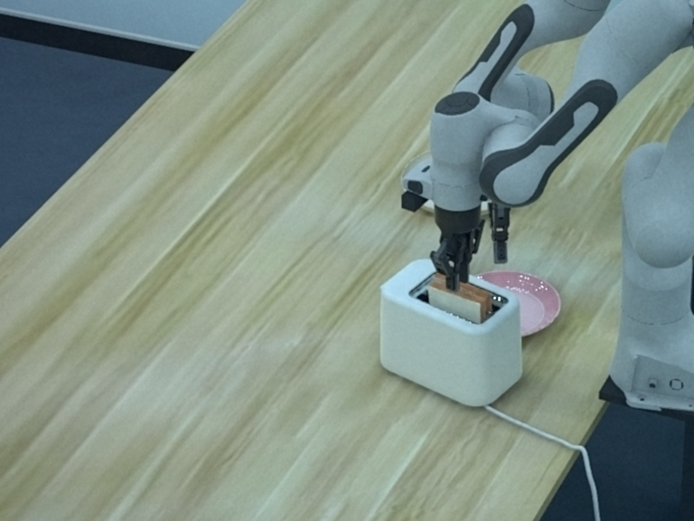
Question: So how far away from us is the white toaster seen at [479, 360] in this picture? A rough figure will do.
Answer: 4.2 meters

Question: Along the viewing direction, how far away is the toaster cord seen at [576, 448]? A rough figure will do.
Answer: 4.1 meters

Question: How far is the toaster cord seen at [576, 448] to pixel [257, 260]? A rough figure will do.
Answer: 0.8 meters

Question: Estimate how far from the lens pixel [604, 293] is. A rough figure will do.
Answer: 4.5 meters

Question: Give the depth of pixel [543, 433] relative to the camera. A rough figure will do.
Answer: 4.2 meters

Question: What is the true 3D distance from the white toaster seen at [479, 360] to pixel [617, 451]? A rough figure will do.
Answer: 1.2 meters

Question: Next, the distance between pixel [158, 320] and pixel [543, 433]. A rough figure will do.
Answer: 0.7 meters

